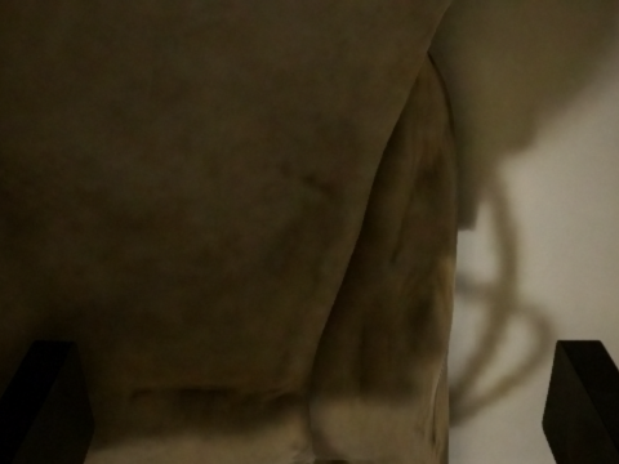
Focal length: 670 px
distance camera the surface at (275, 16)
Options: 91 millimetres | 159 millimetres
91 millimetres
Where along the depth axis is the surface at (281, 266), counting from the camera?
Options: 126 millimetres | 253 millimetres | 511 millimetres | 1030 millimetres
126 millimetres
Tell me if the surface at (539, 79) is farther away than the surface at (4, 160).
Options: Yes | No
Yes
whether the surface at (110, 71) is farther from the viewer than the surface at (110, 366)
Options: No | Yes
No
